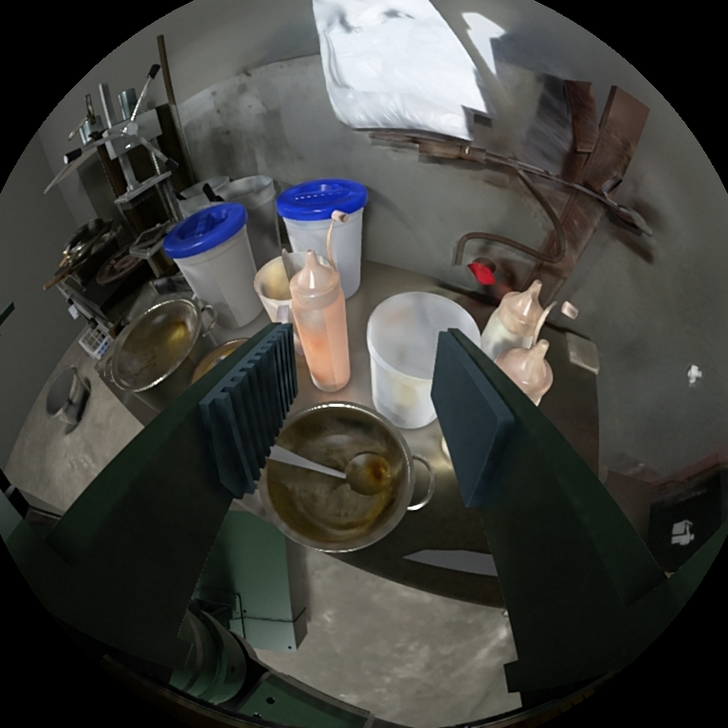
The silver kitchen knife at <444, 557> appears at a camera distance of 0.333 m.
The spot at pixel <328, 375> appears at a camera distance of 0.450 m.
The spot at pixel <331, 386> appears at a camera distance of 0.478 m.
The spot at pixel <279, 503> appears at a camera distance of 0.336 m.
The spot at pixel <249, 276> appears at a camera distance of 0.527 m.
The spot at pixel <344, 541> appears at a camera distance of 0.300 m.
